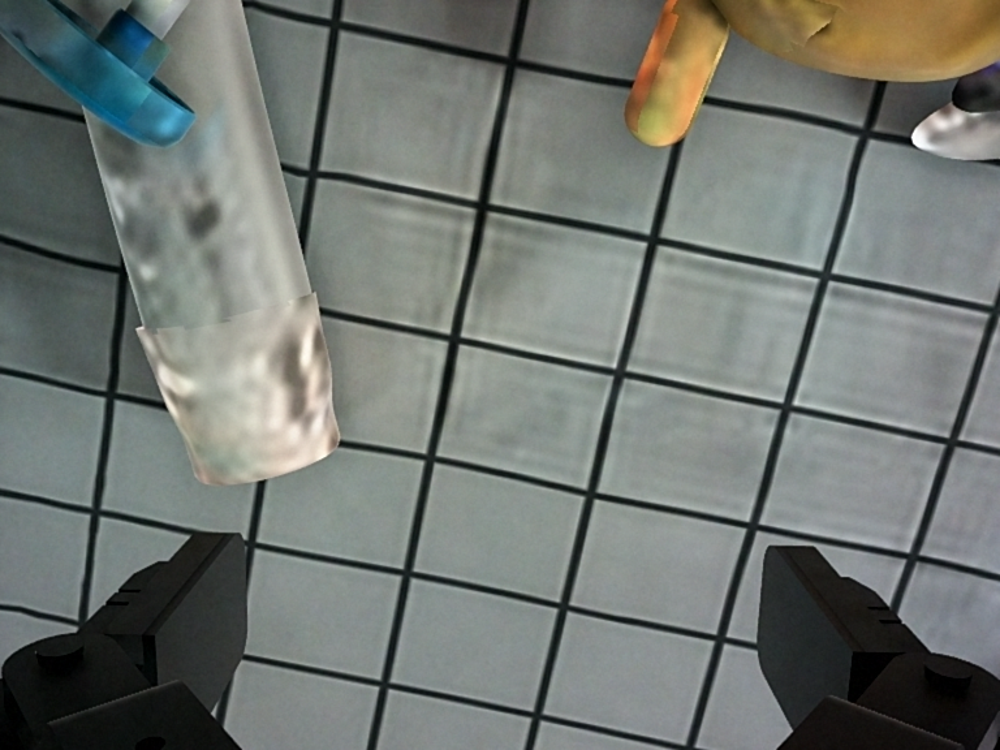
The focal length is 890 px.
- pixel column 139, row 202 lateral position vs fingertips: left by 3.3 inches
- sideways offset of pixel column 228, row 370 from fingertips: left by 2.6 inches
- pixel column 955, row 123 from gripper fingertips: 6.4 inches
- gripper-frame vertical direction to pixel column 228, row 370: up
